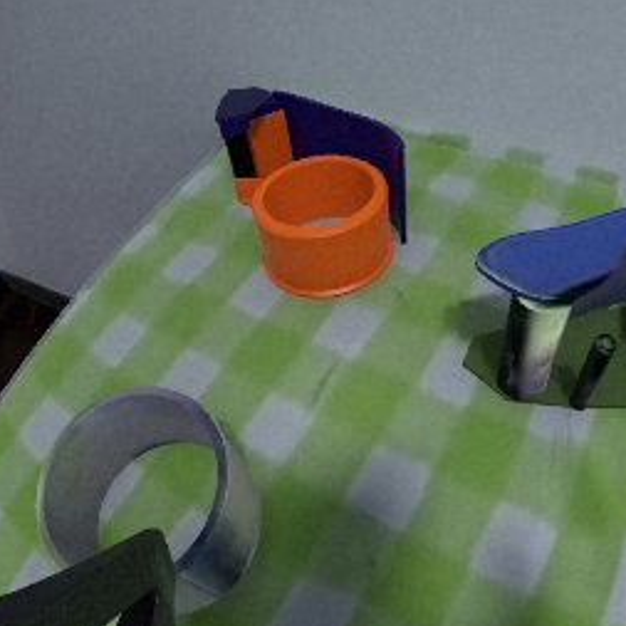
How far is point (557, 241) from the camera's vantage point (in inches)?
7.44

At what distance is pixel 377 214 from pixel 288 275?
0.189ft

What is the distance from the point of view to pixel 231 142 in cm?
32.9

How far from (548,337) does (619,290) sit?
0.091 metres

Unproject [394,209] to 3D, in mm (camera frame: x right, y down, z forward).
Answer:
(46, -60, 294)

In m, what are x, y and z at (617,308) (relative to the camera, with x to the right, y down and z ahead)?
(0.158, -0.004, 0.239)

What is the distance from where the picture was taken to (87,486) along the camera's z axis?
21.0cm

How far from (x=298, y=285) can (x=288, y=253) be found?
2.3 cm

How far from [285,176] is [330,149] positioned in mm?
40

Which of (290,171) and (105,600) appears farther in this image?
(290,171)

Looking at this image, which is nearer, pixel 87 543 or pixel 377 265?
pixel 87 543

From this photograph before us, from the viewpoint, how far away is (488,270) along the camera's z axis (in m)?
0.184

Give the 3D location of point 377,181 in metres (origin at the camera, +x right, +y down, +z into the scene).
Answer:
(0.033, -0.070, 0.268)

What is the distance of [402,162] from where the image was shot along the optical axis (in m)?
0.252

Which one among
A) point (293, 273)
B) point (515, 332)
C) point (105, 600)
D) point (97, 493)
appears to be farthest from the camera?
point (293, 273)

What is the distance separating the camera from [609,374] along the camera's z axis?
0.704 ft

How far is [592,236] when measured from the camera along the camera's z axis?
0.189 m

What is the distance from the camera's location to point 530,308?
17.3 cm

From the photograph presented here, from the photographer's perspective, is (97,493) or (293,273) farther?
(293,273)

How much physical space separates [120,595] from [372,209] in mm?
213

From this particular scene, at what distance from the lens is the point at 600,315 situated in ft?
0.780

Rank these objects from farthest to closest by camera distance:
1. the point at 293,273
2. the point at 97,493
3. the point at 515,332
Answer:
1. the point at 293,273
2. the point at 97,493
3. the point at 515,332

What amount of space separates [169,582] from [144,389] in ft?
0.385
